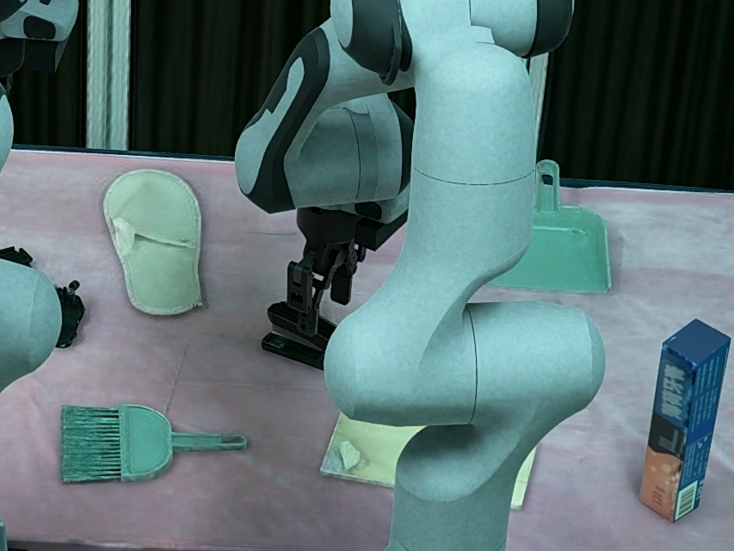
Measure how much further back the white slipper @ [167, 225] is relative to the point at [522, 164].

2.8 ft.

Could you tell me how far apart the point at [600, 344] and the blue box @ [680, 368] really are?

1.0 ft.

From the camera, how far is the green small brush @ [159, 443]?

10.5 ft.

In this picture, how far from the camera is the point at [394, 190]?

10.1 ft.

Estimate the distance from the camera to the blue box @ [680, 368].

10.0 ft.

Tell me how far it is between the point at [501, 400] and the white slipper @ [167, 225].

2.9 ft.

